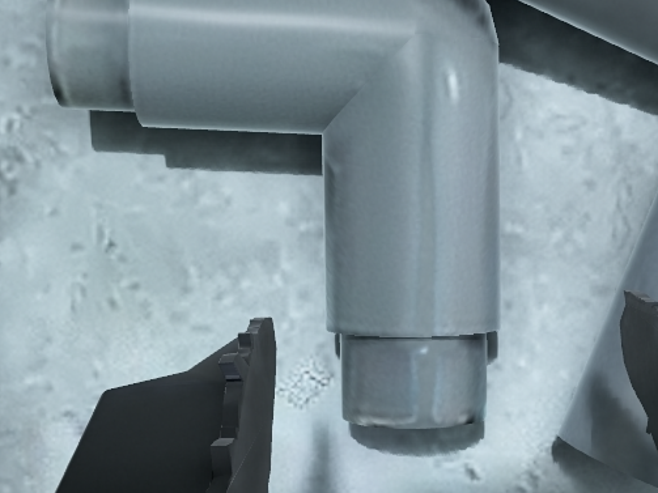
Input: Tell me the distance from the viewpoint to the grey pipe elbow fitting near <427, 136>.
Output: About 16.0 cm.
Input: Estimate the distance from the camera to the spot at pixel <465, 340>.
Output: About 16.5 cm.
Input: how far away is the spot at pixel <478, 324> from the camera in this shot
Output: About 16.3 cm.
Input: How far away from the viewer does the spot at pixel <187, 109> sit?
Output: About 16.6 cm.
